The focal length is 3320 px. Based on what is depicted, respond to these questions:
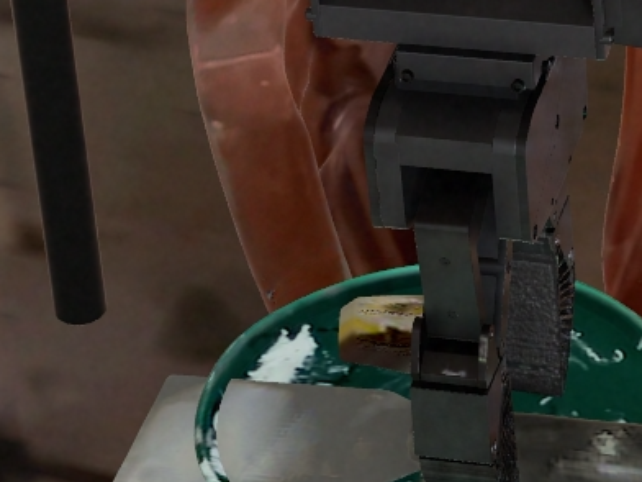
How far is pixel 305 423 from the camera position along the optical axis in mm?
1200

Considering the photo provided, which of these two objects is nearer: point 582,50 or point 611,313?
point 582,50

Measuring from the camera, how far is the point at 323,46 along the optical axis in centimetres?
171.5

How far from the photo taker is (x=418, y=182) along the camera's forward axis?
3.537ft

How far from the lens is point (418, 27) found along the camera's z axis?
1044 millimetres

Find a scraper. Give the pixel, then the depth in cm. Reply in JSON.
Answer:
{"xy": [370, 450], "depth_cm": 118.4}

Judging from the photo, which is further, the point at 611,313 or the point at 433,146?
the point at 611,313

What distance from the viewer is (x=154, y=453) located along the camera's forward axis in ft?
3.923

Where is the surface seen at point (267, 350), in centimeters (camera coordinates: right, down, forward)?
(-2.0, 4.1, 124.3)

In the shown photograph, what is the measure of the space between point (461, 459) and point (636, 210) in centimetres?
99.2

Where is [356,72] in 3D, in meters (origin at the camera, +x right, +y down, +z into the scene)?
(0.019, -0.089, 1.753)

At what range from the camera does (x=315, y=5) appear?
105.1cm

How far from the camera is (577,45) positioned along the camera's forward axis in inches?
40.55

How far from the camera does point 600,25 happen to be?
1023 millimetres

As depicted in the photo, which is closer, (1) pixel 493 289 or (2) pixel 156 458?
(1) pixel 493 289

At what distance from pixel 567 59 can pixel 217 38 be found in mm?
467

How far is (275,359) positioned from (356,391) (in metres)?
0.040

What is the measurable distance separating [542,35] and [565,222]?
143 millimetres
